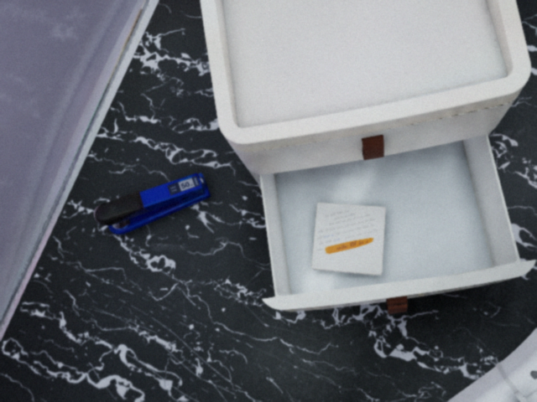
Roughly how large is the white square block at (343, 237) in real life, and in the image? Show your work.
Actual size ~ 7.9 cm
Edges: (313, 235), (384, 241)
Size in pixels = sqrt((384 - 313)**2 + (241 - 235)**2) = 71 px
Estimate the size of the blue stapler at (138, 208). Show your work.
Actual size ~ 14.9 cm
Edges: (101, 223), (206, 184)
Size in pixels = sqrt((206 - 101)**2 + (223 - 184)**2) = 112 px
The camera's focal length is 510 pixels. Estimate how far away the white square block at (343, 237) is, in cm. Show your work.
Depth = focal length * actual size / size in pixels = 510 * 7.9 / 71 = 56.7 cm
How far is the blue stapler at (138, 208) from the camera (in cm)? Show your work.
Depth = focal length * actual size / size in pixels = 510 * 14.9 / 112 = 67.8 cm
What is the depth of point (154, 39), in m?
0.80
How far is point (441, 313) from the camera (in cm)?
62.9
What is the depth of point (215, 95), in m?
0.47
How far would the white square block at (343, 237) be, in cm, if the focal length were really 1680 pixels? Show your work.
Depth = focal length * actual size / size in pixels = 1680 * 7.9 / 71 = 186.9 cm
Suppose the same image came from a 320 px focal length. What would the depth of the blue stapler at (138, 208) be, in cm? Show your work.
Depth = focal length * actual size / size in pixels = 320 * 14.9 / 112 = 42.6 cm
